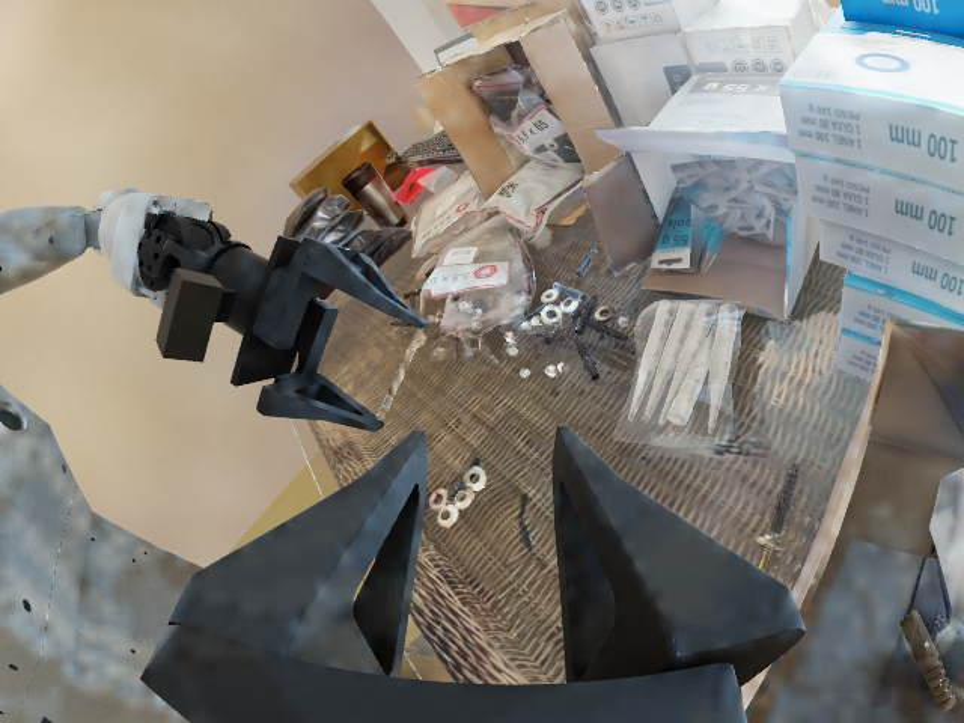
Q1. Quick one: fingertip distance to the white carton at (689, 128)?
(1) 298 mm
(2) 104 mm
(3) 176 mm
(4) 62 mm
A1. 1

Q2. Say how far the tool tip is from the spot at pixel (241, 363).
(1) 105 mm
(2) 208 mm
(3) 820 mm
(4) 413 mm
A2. 2

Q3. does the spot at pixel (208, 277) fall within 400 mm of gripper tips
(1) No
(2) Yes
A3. 2

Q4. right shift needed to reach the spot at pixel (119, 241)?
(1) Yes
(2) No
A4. 2

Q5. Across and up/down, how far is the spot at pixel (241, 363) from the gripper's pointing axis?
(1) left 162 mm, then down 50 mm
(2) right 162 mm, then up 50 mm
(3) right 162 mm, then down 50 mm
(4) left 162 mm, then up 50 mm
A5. 1

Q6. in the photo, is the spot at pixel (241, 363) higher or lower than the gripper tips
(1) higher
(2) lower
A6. 1

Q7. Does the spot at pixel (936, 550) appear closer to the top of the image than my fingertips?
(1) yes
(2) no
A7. 2

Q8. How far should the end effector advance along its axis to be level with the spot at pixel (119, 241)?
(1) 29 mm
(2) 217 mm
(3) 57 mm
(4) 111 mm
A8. 2

